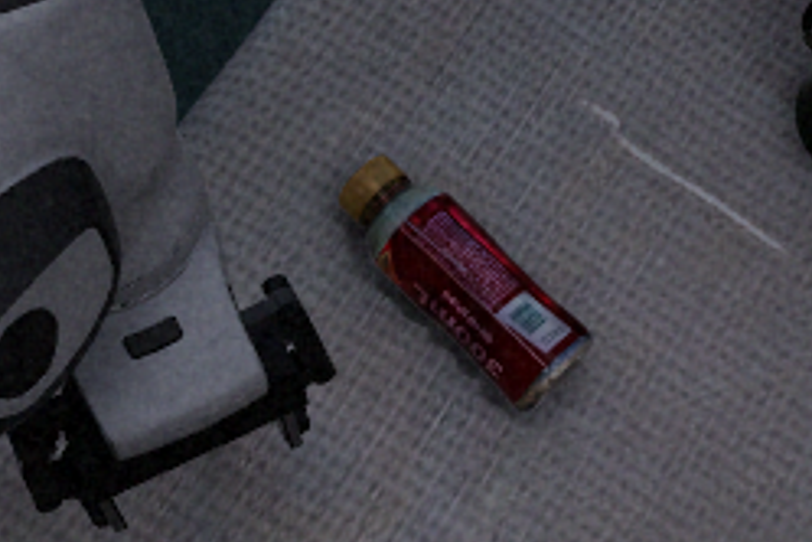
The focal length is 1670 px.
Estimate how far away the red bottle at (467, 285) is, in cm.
94.3
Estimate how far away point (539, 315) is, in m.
0.915
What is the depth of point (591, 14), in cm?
104.6
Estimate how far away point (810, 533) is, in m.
0.962
